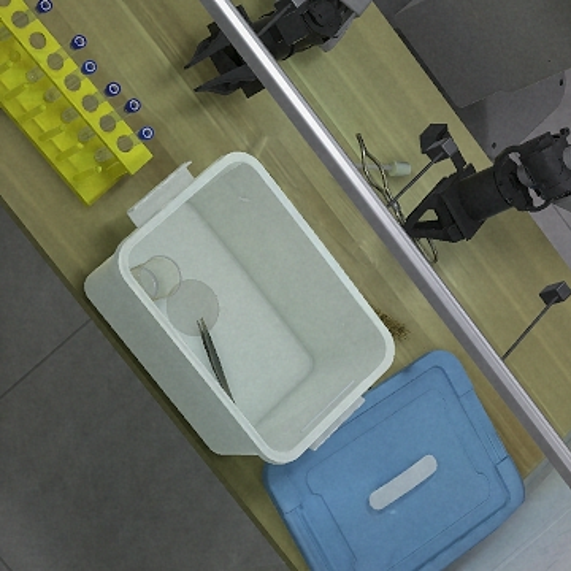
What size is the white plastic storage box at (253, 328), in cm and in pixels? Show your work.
Actual span ≈ 35.9 cm
Endpoints: (145, 195), (334, 429)
Apparent span = √((334 - 145)² + (429 - 195)²) = 301 px
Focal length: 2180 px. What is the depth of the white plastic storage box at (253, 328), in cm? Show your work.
Depth = focal length × actual span / apparent span = 2180 × 35.9 / 301 = 260.0 cm
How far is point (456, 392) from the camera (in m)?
2.922
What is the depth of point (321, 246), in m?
2.660
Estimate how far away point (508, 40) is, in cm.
297.1
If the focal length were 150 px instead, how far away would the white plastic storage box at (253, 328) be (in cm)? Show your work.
Depth = focal length × actual span / apparent span = 150 × 35.9 / 301 = 17.9 cm
